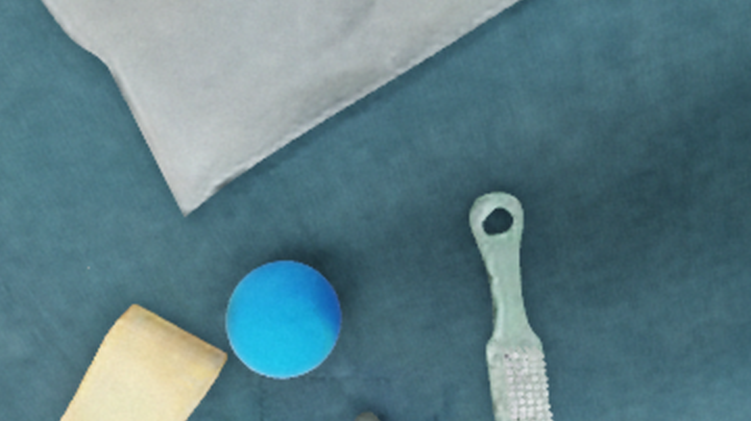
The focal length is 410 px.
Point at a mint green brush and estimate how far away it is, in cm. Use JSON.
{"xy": [514, 413], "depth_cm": 26.2}
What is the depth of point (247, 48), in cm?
19.9
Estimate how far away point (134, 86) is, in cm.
21.6
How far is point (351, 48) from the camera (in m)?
0.204
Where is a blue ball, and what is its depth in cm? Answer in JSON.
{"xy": [276, 301], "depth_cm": 20.0}
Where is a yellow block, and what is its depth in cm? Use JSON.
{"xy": [138, 369], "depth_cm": 24.5}
